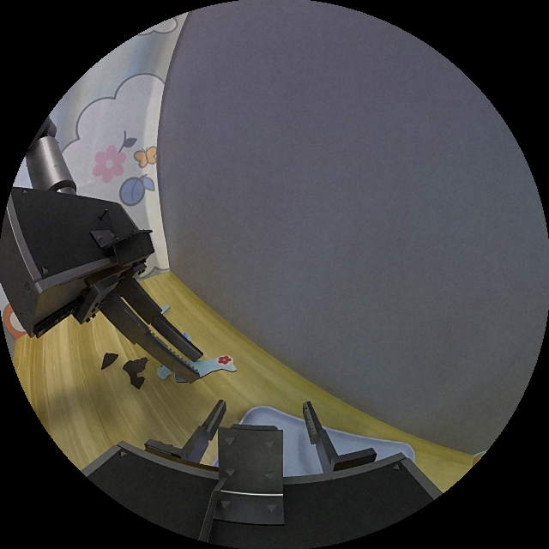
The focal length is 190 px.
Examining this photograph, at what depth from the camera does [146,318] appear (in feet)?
0.455

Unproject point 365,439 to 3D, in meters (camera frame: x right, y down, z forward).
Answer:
(0.140, 0.254, 0.191)

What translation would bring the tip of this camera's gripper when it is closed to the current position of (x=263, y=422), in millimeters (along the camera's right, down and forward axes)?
(-6, 87, 66)

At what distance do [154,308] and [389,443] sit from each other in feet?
1.222

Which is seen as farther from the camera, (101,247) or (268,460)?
(101,247)

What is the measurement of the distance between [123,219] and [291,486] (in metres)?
0.250

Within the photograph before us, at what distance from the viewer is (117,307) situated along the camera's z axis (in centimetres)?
9.9

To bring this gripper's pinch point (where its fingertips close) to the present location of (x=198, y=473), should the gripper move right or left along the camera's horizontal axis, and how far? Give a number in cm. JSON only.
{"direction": "left", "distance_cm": 2.7}

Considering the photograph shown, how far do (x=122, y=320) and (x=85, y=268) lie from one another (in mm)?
47

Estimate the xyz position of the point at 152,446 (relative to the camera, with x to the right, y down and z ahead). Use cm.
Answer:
(-7.1, 10.0, 6.2)

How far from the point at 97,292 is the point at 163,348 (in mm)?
63

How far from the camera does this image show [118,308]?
3.93 inches

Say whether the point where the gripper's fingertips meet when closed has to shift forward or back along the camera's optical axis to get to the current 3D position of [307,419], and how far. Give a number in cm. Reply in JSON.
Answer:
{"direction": "back", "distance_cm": 2.9}

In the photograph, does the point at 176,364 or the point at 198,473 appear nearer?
the point at 198,473

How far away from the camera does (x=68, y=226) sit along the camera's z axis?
0.225ft

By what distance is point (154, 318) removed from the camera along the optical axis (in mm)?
141

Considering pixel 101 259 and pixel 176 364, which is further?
pixel 176 364

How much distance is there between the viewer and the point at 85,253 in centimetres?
7.7

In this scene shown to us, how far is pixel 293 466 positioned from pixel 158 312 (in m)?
0.262

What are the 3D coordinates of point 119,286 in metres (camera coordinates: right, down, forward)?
(-0.134, 0.011, 0.127)

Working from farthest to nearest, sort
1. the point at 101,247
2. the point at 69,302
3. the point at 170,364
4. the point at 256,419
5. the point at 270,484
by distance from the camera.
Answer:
the point at 256,419
the point at 170,364
the point at 101,247
the point at 69,302
the point at 270,484

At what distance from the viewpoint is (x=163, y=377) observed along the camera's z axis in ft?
0.839

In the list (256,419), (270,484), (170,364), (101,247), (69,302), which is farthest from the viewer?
(256,419)

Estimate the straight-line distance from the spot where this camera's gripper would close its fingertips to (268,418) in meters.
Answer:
0.111

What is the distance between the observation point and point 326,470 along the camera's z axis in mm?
70

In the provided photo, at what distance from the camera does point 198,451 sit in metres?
0.083

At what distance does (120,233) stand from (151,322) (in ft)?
0.284
